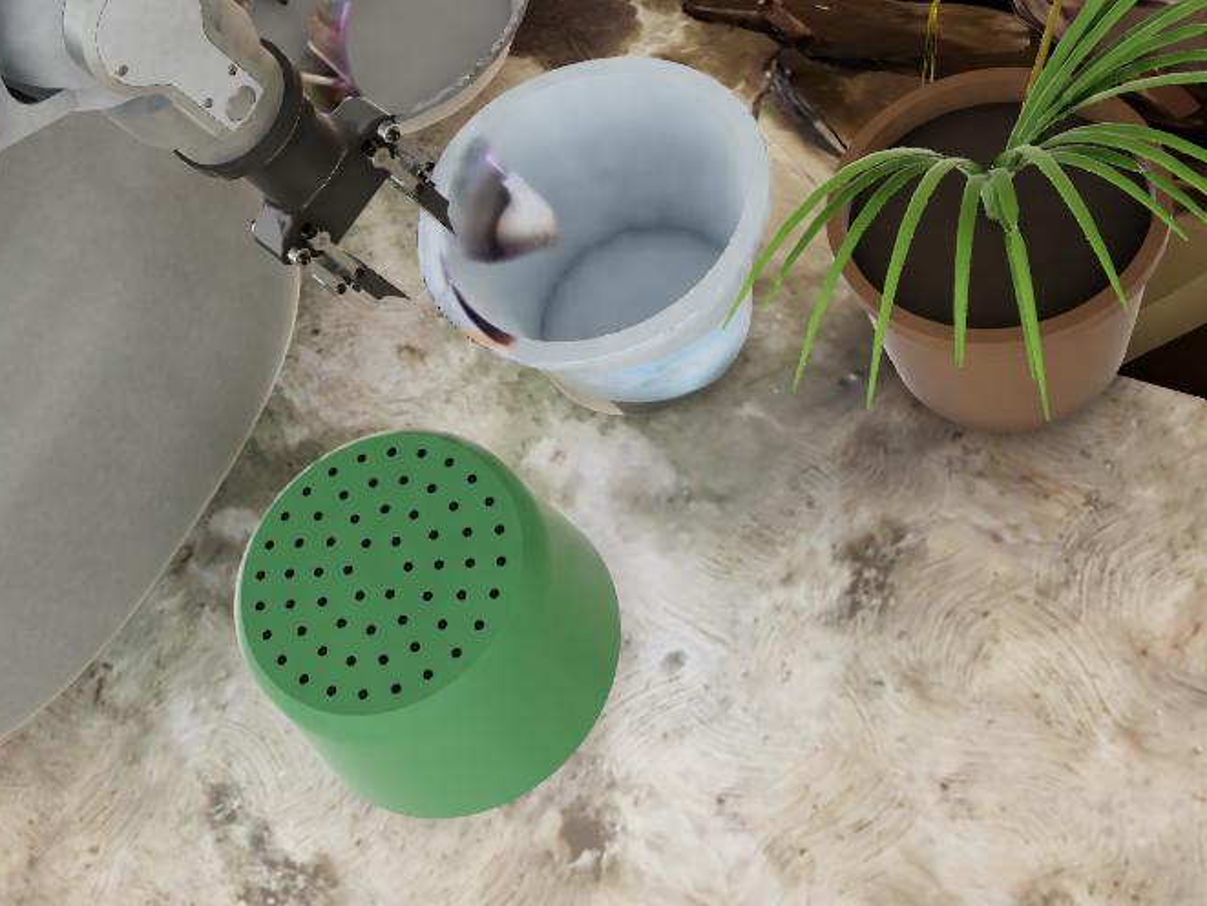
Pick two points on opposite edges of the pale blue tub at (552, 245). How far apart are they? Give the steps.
Physical span ≈ 22.0 cm
Opposite edges: (562, 391), (622, 56)
Span in pixels = √((622 - 562)² + (391 - 56)²) = 340 px
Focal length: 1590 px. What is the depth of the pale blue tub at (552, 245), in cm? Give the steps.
Distance = focal length × physical span / span in pixels = 1590 × 22.0 / 340 = 102.9 cm
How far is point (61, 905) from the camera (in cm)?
102.4
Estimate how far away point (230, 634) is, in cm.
108.3
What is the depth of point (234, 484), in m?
1.144
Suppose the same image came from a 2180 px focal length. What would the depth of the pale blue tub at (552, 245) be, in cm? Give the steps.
Distance = focal length × physical span / span in pixels = 2180 × 22.0 / 340 = 141.1 cm
